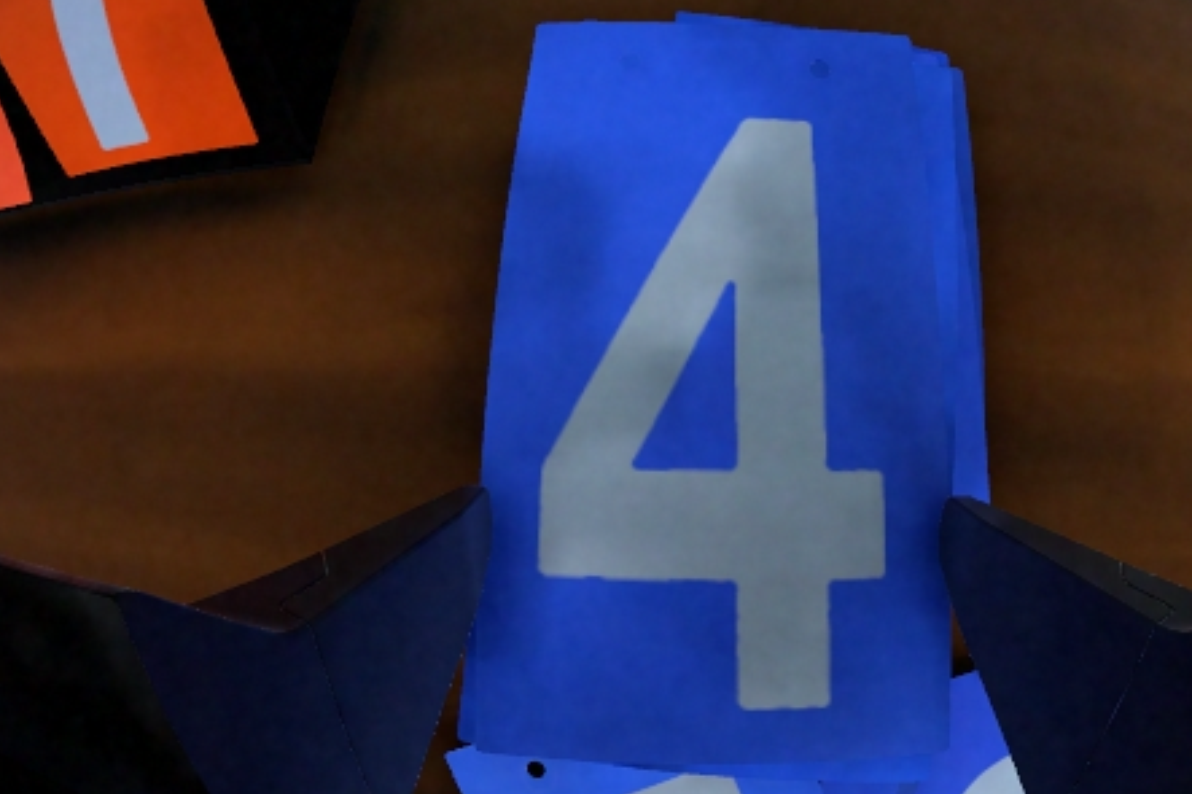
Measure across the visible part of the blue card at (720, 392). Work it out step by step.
Real size ≈ 7.9 cm
Edge pixels: (487, 392), (943, 392)
Size in pixels = 943 - 487 = 456 px
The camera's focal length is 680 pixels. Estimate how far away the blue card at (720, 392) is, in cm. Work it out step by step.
Distance from the camera = focal length * real size / size in pixels = 680 * 7.9 / 456 = 11.8 cm
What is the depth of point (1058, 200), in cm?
17.6
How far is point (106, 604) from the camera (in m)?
0.033
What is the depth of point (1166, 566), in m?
0.157
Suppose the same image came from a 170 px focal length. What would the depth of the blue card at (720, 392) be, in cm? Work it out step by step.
Distance from the camera = focal length * real size / size in pixels = 170 * 7.9 / 456 = 2.9 cm
